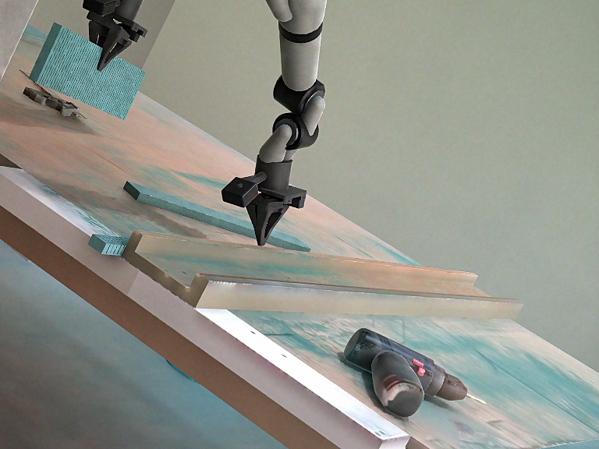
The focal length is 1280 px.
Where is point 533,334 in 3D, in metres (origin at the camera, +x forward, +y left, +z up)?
(2.787, -0.510, -0.240)

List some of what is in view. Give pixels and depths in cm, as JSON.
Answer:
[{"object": "combination square", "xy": [40, 98], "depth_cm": 248.7}, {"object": "cordless drill", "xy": [391, 366], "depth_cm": 171.3}, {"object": "teal panel", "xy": [63, 54], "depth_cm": 212.3}, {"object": "narrow teal grooved strip", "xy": [101, 242], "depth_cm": 170.5}]

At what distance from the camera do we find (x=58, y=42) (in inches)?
82.26

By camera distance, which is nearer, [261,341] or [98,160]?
[261,341]

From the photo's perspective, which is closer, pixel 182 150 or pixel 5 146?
pixel 5 146

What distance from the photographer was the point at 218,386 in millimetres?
1815

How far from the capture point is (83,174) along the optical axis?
2.101 metres

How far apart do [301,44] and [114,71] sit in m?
0.588

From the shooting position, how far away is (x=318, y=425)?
1.584 m

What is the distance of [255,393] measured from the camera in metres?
1.787

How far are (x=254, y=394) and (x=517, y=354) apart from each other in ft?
2.781

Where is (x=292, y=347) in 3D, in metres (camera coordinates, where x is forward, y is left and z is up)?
(1.737, 0.009, -0.167)

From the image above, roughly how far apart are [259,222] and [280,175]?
84 millimetres

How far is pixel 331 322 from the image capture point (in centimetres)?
197.9

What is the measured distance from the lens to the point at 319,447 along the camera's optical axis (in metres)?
1.737

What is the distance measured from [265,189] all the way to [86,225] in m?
0.325

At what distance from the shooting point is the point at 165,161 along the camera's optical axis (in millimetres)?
2573

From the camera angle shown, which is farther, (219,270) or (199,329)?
(219,270)
